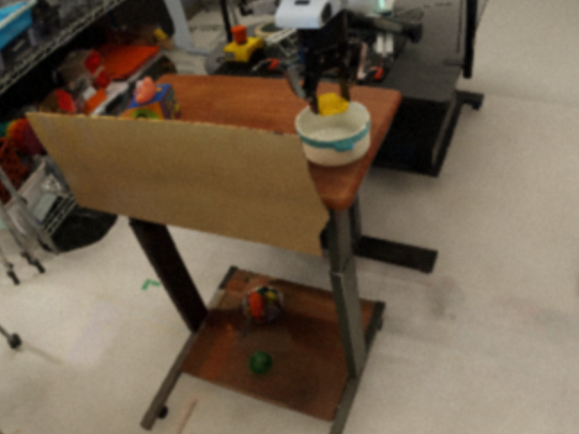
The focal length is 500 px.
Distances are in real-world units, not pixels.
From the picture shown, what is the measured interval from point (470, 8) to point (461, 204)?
90.0 centimetres

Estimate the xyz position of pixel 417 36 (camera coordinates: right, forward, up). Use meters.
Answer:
(0.294, 1.119, 0.434)

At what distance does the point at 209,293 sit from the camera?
5.455 ft

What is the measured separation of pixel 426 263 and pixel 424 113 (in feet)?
2.32

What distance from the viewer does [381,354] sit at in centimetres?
139.3

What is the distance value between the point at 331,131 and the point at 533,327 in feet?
3.05

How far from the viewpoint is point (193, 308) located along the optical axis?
142.6 cm

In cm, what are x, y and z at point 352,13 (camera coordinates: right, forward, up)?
(15.1, 120.2, 52.0)

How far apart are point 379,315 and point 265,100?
711 millimetres

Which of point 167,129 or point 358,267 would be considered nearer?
point 167,129

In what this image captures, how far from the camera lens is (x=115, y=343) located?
1578mm

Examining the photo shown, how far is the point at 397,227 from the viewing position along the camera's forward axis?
5.690 feet

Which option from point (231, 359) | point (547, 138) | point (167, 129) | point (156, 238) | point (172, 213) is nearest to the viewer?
point (167, 129)

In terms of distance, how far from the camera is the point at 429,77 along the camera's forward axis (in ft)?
3.56

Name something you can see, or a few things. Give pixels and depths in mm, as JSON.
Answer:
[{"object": "emergency stop box", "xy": [240, 54], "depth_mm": 1213}, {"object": "brown cardboard panel", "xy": [249, 172], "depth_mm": 737}]

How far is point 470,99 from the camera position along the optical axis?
211.0 centimetres

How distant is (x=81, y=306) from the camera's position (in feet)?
5.65

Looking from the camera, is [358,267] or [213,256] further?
[213,256]
